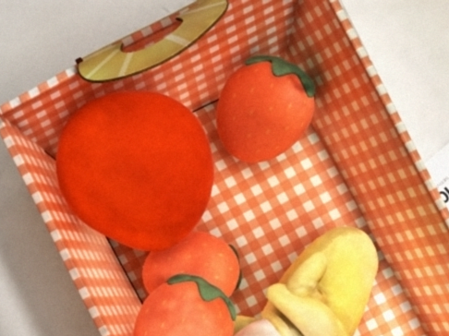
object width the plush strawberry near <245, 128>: 49 mm
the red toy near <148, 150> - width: 83 mm
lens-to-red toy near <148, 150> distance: 670 mm
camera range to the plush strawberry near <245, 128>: 707 mm
